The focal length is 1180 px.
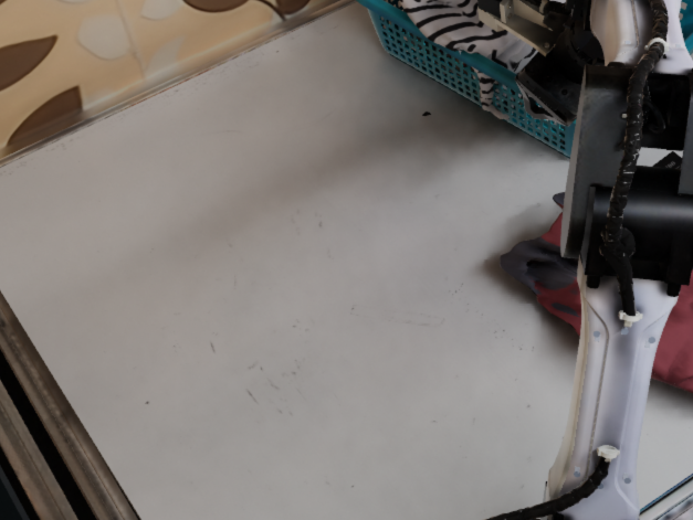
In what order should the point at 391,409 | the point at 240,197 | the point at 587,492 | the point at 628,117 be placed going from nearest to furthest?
the point at 628,117
the point at 587,492
the point at 391,409
the point at 240,197

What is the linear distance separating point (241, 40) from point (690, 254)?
0.802 m

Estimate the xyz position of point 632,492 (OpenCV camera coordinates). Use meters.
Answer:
(0.199, 0.162, 0.825)

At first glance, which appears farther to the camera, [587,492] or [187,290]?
[187,290]

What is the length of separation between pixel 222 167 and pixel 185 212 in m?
0.073

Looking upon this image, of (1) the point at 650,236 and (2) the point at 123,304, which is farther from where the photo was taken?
(2) the point at 123,304

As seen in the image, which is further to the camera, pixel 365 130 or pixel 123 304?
pixel 365 130

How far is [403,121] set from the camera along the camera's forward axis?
1315mm

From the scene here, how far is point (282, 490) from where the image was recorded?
104.2 centimetres

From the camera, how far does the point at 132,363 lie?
1125 mm

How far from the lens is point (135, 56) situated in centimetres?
134.4

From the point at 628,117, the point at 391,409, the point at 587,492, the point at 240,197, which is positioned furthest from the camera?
the point at 240,197

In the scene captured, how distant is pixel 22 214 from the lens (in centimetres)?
124.1

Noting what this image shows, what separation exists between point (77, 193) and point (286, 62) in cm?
29.5

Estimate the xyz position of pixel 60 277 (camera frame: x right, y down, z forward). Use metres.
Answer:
(-0.291, 0.018, 1.190)

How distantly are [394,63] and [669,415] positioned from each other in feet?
1.731

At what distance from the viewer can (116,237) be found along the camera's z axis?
4.002 feet

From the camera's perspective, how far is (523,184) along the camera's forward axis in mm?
1256

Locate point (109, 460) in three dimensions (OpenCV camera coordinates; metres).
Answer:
(-0.214, 0.182, 1.062)

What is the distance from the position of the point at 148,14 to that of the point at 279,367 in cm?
45.2

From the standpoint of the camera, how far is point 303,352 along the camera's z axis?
1130 mm

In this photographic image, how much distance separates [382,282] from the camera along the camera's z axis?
1180 millimetres

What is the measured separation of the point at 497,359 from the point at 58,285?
44.5cm
